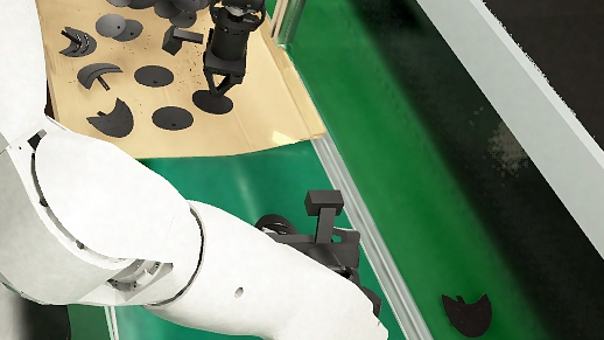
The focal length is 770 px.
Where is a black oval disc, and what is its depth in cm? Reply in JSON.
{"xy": [204, 97], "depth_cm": 130.7}
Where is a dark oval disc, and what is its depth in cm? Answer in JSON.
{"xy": [160, 116], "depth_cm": 131.2}
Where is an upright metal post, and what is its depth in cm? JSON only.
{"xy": [289, 20], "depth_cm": 142.7}
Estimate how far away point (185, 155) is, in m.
1.26
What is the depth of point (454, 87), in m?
1.52
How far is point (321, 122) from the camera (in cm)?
133.4
